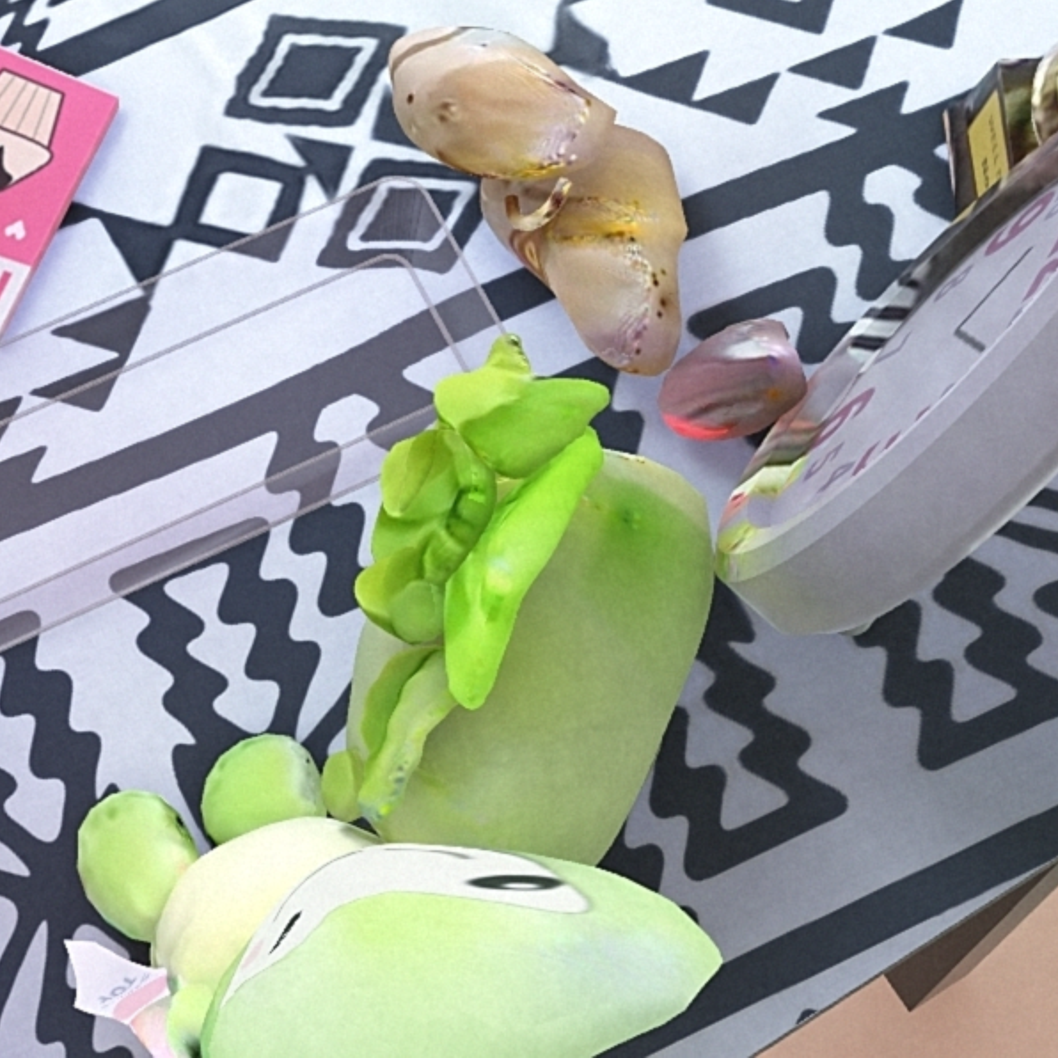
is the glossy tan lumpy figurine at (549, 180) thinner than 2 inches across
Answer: No.
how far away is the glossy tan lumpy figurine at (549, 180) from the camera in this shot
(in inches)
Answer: Approx. 48.6 inches.
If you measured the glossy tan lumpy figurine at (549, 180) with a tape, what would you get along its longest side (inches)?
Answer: Approx. 5.9 inches.
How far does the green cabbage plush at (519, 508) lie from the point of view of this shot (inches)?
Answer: Approx. 40.6 inches.
